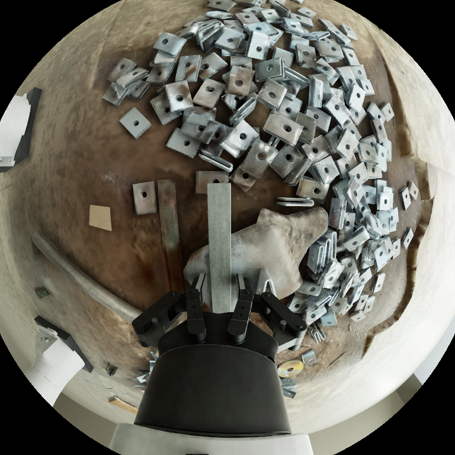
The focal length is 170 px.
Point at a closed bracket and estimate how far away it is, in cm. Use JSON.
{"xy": [251, 161], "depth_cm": 19.3}
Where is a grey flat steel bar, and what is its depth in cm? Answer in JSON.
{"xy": [219, 208], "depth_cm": 18.0}
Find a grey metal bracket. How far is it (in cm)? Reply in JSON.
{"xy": [263, 281], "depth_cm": 17.9}
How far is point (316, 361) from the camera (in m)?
0.28
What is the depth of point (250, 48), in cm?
13.6
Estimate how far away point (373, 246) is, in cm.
20.3
